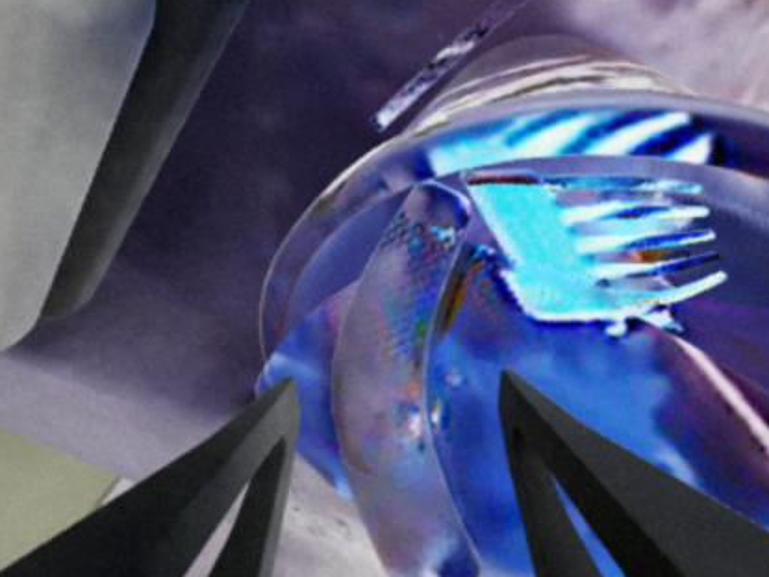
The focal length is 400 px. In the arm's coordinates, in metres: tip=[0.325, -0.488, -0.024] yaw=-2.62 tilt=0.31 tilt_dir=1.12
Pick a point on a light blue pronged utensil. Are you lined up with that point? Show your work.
Light blue pronged utensil: pixel (521, 197)
Going straight down, the gripper lands at: (406, 363)
Offset right in the picture ≈ 0.028 m
Offset up in the picture ≈ 0.039 m
Picture right, in the arm's axes = (cos(yaw), sin(yaw)) = (cos(-2.62), sin(-2.62)) = (-0.867, -0.498)
Picture up, in the arm's axes = (-sin(yaw), cos(yaw)) = (0.498, -0.867)
Move = offset right · picture right + offset up · picture up = 0.028 · (-0.867, -0.498) + 0.039 · (0.498, -0.867) = (-0.005, -0.048) m
New position = tip + move = (0.325, -0.488) + (-0.005, -0.048) = (0.320, -0.536) m
Distance to move = √((-0.005)² + (-0.048)²) = 0.048 m
Lined up (within 0.02 m)? 0.048 ≥ 0.02, so no
